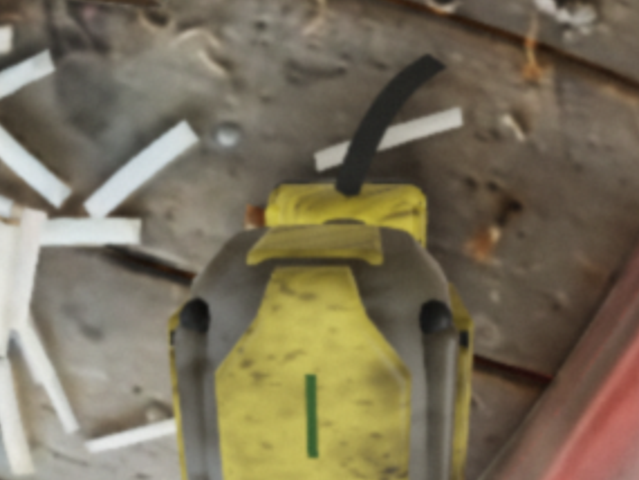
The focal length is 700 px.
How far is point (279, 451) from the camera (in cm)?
10.8
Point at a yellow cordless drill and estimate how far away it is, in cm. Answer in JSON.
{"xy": [267, 440], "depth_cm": 10.8}
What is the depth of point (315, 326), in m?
0.102
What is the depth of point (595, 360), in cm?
30.2
